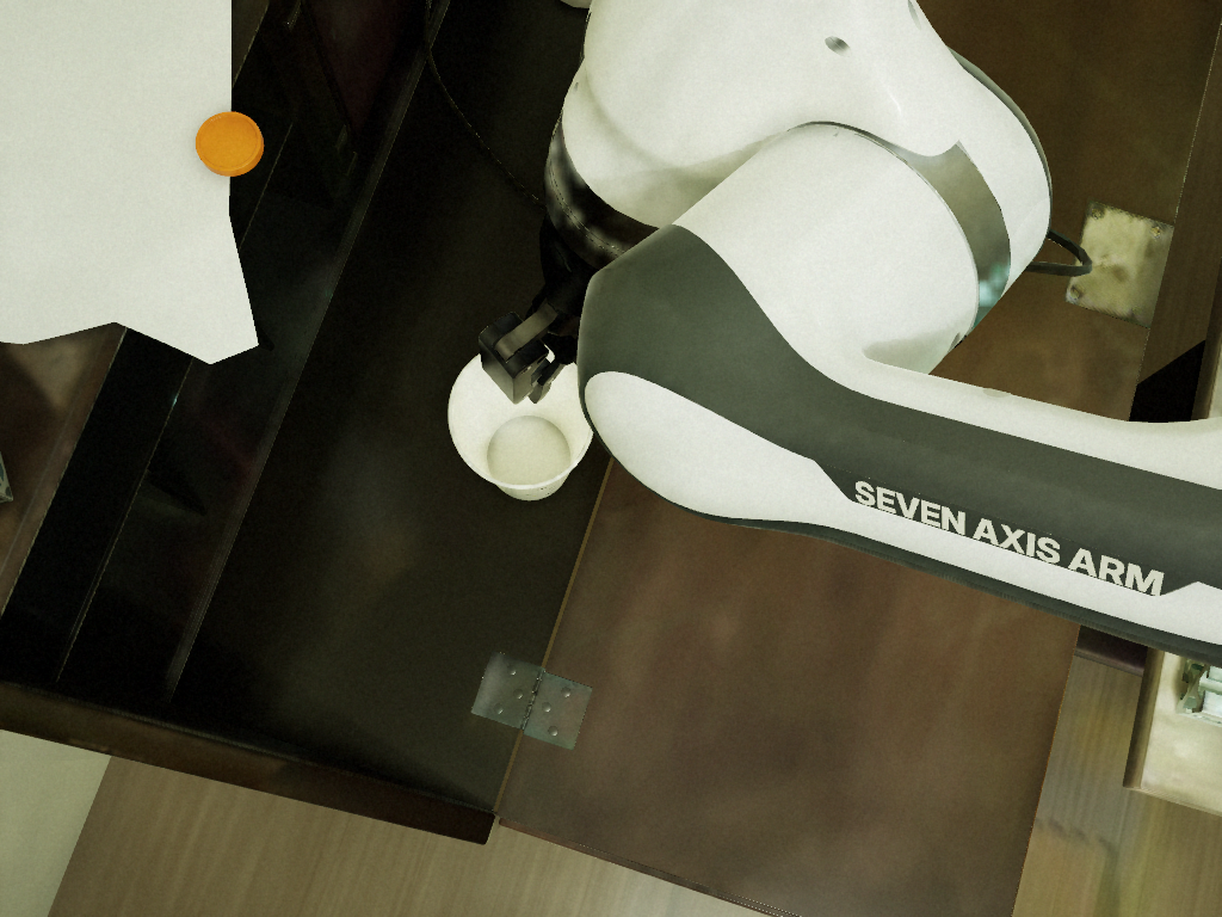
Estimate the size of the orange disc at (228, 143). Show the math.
Actual span ≈ 3.2 cm
Edge pixels: (214, 114), (244, 173)
Span in the image = √((244 - 214)² + (173 - 114)²) = 66 px
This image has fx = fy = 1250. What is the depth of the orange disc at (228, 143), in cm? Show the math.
Distance from the camera = focal length × actual span / span in the image = 1250 × 3.2 / 66 = 60.6 cm
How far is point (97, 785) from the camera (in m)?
1.55
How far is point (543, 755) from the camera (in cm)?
80.1
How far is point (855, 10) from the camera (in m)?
0.38
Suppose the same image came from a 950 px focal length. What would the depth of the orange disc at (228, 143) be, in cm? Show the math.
Distance from the camera = focal length × actual span / span in the image = 950 × 3.2 / 66 = 46.1 cm
